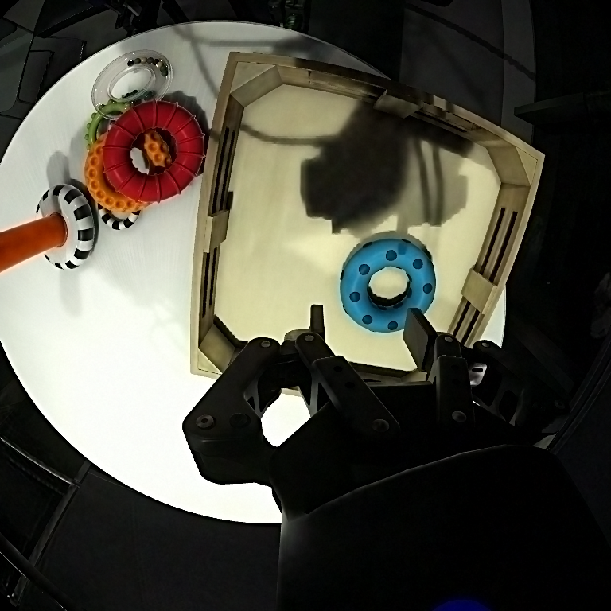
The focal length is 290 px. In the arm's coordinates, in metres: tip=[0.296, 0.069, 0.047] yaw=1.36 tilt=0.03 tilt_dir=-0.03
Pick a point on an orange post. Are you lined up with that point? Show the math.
Orange post: at (73, 228)
Where the gripper would land: (348, 269)
Gap right in the picture ~ -0.298 m
Gap up in the picture ~ 0.051 m
Picture right, in the arm's axes = (cos(yaw), sin(yaw)) = (cos(1.36), sin(1.36)) = (0.209, 0.978)
Picture up, in the arm's axes = (-sin(yaw), cos(yaw)) = (-0.978, 0.209)
Move = gap right * picture right + gap up * picture up = -0.298 * (0.209, 0.978) + 0.051 * (-0.978, 0.209) = (-0.112, -0.281) m
Target = tip + move = (0.296, 0.069) + (-0.112, -0.281) = (0.184, -0.212) m
Length of the move = sqrt((-0.112)**2 + (-0.281)**2) = 0.302 m
Lined up (within 0.02 m)? 0.302 >= 0.02, so no
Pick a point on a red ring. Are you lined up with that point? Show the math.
Red ring: at (117, 143)
Where the gripper would land: (348, 269)
Gap right in the picture ~ -0.191 m
Gap up in the picture ~ 0.122 m
Picture right, in the arm's axes = (cos(yaw), sin(yaw)) = (cos(1.36), sin(1.36)) = (0.209, 0.978)
Picture up, in the arm's axes = (-sin(yaw), cos(yaw)) = (-0.978, 0.209)
Move = gap right * picture right + gap up * picture up = -0.191 * (0.209, 0.978) + 0.122 * (-0.978, 0.209) = (-0.159, -0.161) m
Target = tip + move = (0.296, 0.069) + (-0.159, -0.161) = (0.137, -0.092) m
Length of the move = sqrt((-0.159)**2 + (-0.161)**2) = 0.226 m
Lined up (within 0.02 m)? 0.226 >= 0.02, so no
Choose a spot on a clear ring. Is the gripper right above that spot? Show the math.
Clear ring: at (152, 91)
Where the gripper would land: (348, 269)
Gap right in the picture ~ -0.176 m
Gap up in the picture ~ 0.172 m
Picture right, in the arm's axes = (cos(yaw), sin(yaw)) = (cos(1.36), sin(1.36)) = (0.209, 0.978)
Picture up, in the arm's axes = (-sin(yaw), cos(yaw)) = (-0.978, 0.209)
Move = gap right * picture right + gap up * picture up = -0.176 * (0.209, 0.978) + 0.172 * (-0.978, 0.209) = (-0.205, -0.136) m
Target = tip + move = (0.296, 0.069) + (-0.205, -0.136) = (0.091, -0.067) m
Length of the move = sqrt((-0.205)**2 + (-0.136)**2) = 0.246 m
Lined up (within 0.02 m)? 0.246 >= 0.02, so no
